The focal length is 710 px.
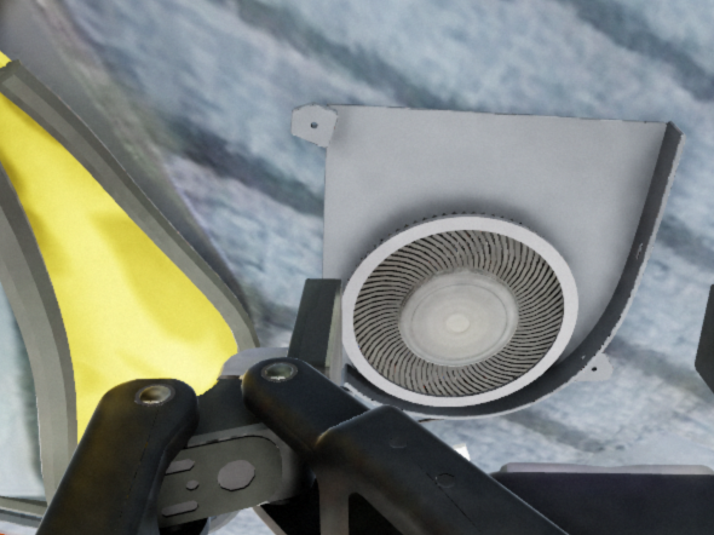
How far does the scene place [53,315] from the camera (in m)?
0.15

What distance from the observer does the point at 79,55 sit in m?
0.15

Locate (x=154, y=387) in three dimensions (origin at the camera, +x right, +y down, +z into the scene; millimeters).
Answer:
(-31, 19, 112)

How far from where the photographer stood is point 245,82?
15.8 cm

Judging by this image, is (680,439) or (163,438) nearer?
(163,438)

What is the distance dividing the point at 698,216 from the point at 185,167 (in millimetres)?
128

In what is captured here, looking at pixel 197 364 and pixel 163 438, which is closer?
pixel 163 438

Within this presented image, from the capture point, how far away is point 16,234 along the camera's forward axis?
132mm

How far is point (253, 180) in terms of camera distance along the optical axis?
0.562 feet

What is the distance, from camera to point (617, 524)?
0.288 ft

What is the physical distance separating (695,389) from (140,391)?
0.552 ft

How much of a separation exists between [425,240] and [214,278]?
5.2cm

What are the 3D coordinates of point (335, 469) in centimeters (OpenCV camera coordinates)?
(-0.3, 2.7, 9.5)

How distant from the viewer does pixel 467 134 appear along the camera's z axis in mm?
163

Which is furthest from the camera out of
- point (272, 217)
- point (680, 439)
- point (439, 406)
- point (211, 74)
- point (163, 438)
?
point (680, 439)

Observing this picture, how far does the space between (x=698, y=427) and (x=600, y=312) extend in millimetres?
63

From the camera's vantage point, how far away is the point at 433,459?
0.09 metres
